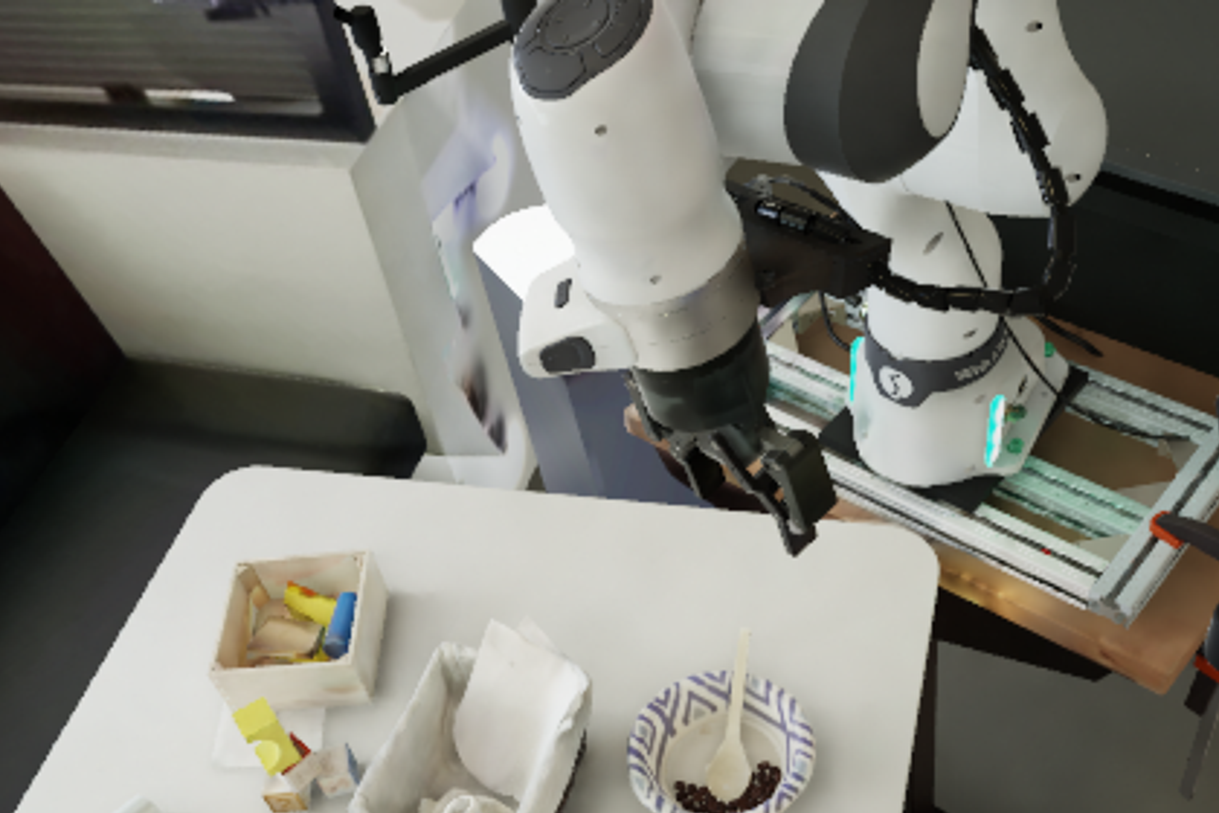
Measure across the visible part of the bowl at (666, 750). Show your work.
Physical span: about 15.1 cm
Opposite edges: (627, 750), (814, 750)
Apparent span = 814 - 627 = 187 px
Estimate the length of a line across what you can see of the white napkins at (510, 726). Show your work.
Physical span: about 14.2 cm
Opposite edges: (487, 789), (545, 634)
Apparent span = sqrt((545 - 487)^2 + (789 - 634)^2) = 165 px
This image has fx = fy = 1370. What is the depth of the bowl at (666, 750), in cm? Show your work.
Depth = focal length * physical span / apparent span = 1370 * 15.1 / 187 = 110.6 cm
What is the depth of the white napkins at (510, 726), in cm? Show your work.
Depth = focal length * physical span / apparent span = 1370 * 14.2 / 165 = 117.9 cm
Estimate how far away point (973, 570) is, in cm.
124.0
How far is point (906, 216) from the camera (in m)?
1.094
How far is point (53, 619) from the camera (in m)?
1.716
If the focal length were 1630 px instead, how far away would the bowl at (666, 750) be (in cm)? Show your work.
Depth = focal length * physical span / apparent span = 1630 * 15.1 / 187 = 131.6 cm
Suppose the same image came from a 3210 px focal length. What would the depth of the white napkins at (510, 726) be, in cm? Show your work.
Depth = focal length * physical span / apparent span = 3210 * 14.2 / 165 = 276.3 cm
